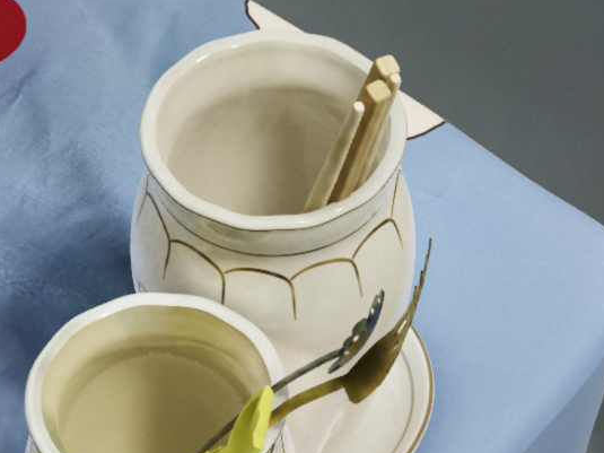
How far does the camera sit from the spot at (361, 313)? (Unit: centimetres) 111.4
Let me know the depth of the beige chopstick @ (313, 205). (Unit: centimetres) 107.3
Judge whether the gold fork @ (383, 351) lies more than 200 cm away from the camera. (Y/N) N
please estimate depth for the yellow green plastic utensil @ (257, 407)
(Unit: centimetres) 104.2
